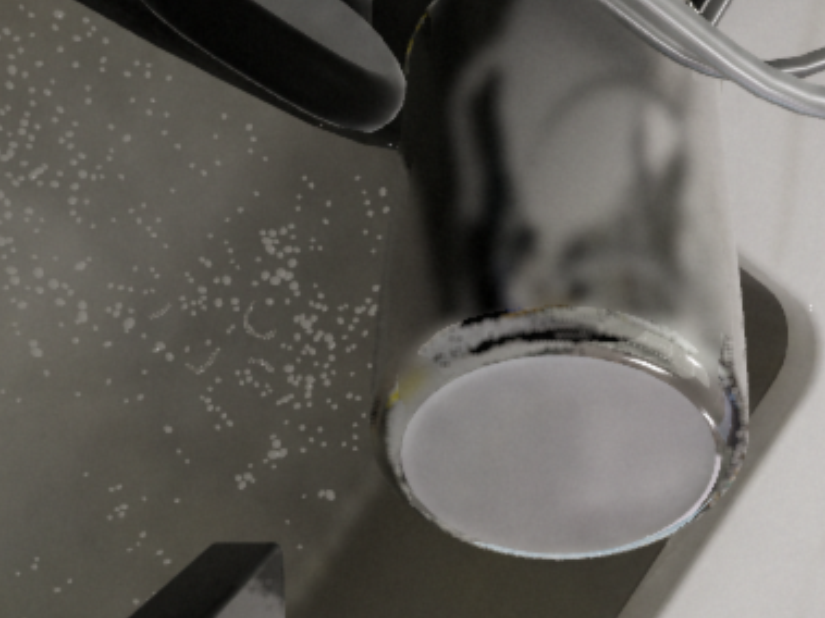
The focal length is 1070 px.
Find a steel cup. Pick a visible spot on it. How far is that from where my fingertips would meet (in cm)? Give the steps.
Where the fingertips would meet: at (637, 606), depth ≈ 11.7 cm
Steel cup: at (593, 397), depth ≈ 14.4 cm
Ahead = object depth - fingertip depth = 14.4 - 11.7 = 2.7 cm
Right of the fingertips ≈ -0.4 cm
Down from the fingertips ≈ -2.1 cm
Distance = sqrt(ahead^2 + right^2 + down^2) = sqrt(2.7^2 + (-0.4)^2 + (-2.1)^2) = 3.4 cm
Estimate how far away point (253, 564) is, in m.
0.098
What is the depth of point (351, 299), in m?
0.499
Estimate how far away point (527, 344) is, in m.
0.137
